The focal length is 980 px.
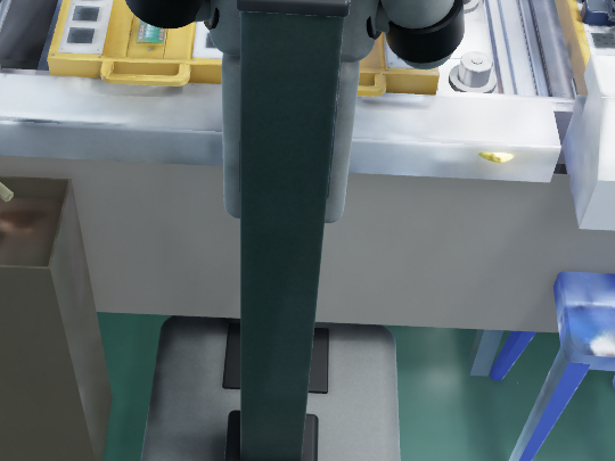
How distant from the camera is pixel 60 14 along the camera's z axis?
1.585m

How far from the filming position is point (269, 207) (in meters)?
1.163

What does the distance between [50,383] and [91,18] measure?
0.612m

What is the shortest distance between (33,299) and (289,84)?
0.668 m

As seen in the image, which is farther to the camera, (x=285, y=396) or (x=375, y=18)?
(x=285, y=396)

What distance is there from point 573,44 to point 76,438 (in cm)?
112.5

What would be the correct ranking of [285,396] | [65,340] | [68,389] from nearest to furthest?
1. [285,396]
2. [65,340]
3. [68,389]

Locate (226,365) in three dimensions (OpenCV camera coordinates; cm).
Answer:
(-15.5, 25.9, 187.2)

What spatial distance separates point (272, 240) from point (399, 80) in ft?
1.483

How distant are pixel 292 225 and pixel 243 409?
43.5 cm

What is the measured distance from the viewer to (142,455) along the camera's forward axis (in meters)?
1.766

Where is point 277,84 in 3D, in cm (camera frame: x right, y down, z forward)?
(-3.1, -15.1, 102.2)

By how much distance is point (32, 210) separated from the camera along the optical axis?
157.0 cm

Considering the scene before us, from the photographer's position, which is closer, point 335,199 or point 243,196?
point 243,196

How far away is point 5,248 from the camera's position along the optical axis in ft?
4.968

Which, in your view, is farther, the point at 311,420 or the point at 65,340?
the point at 311,420

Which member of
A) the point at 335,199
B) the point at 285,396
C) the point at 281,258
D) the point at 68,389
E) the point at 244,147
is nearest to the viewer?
the point at 244,147

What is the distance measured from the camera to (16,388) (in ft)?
5.521

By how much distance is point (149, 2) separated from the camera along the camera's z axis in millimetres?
1098

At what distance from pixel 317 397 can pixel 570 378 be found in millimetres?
467

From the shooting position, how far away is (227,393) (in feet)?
6.036

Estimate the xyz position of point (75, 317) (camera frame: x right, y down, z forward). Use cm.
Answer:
(-38.6, 14.4, 163.4)

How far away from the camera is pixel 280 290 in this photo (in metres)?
1.283
